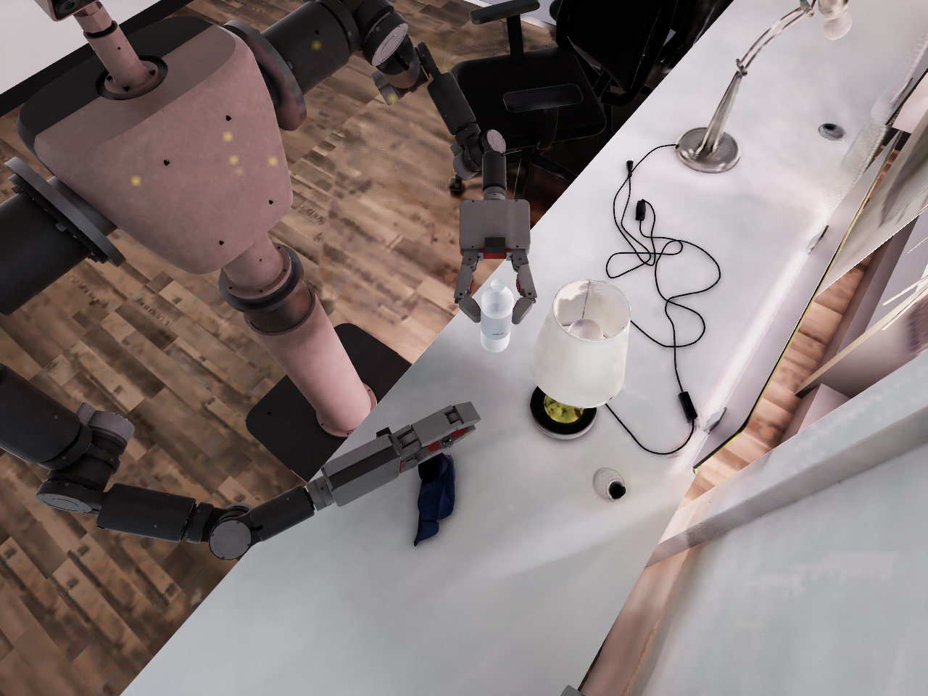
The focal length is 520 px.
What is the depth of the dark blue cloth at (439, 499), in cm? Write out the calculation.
Real size ≈ 6.8 cm
Edge pixels: (418, 499), (454, 500)
Size in the image = √((454 - 418)² + (500 - 499)²) = 36 px
Distance = focal length · real size / size in the image = 520 · 6.8 / 36 = 98.2 cm
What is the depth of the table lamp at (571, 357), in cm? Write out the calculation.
Real size ≈ 15.7 cm
Edge pixels: (530, 353), (625, 363)
Size in the image = √((625 - 530)² + (363 - 353)²) = 96 px
Distance = focal length · real size / size in the image = 520 · 15.7 / 96 = 85.0 cm
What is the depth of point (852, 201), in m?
1.11
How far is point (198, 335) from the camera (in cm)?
211.7
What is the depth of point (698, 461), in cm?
96.3
